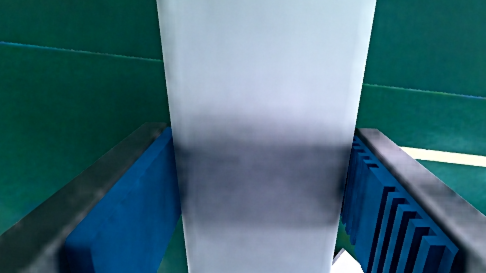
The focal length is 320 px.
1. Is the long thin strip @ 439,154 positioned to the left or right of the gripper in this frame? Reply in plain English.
The long thin strip @ 439,154? right.
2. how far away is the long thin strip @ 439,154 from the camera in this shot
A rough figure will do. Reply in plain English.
Looks like 19cm.
